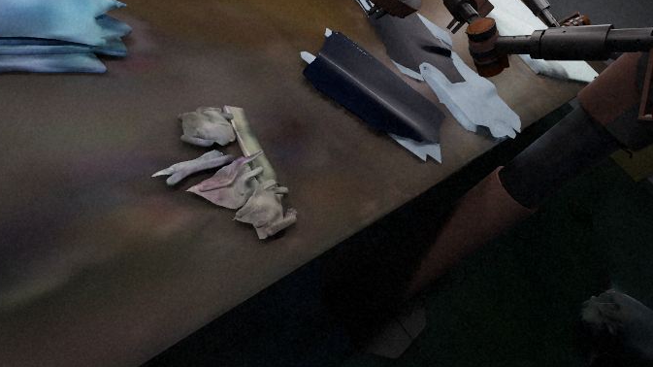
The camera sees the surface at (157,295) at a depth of 54.5 cm.
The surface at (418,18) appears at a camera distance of 170.0 cm.
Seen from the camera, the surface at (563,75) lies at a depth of 238.5 cm.
